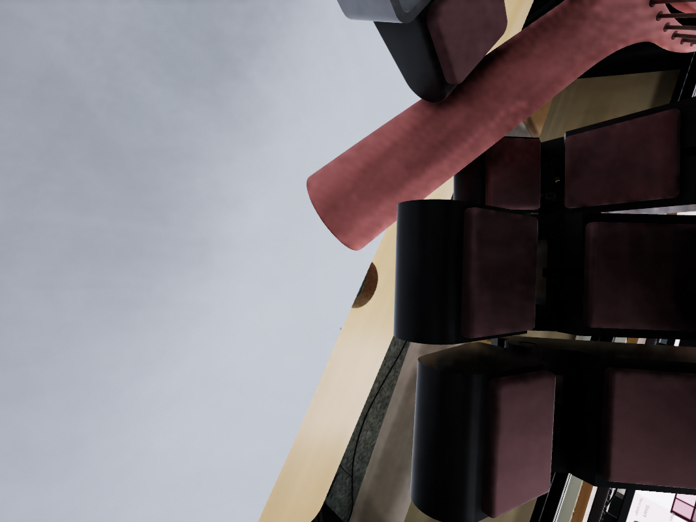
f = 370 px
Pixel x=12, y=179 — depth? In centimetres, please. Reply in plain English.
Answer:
The estimated depth of pixel x=12, y=179 from the camera is 16.9 cm.
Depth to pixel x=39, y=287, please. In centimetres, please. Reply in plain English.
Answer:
Pixel x=39, y=287 lies at roughly 18.3 cm from the camera.
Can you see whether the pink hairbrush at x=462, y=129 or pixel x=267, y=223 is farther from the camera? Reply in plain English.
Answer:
Looking at the pink hairbrush at x=462, y=129 and pixel x=267, y=223, the one further back is pixel x=267, y=223.
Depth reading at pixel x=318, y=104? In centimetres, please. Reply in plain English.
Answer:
Relative to the camera, pixel x=318, y=104 sits at a depth of 26.9 cm.
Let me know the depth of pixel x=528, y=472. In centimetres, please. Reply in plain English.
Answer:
The camera is separated from pixel x=528, y=472 by 6.7 cm.
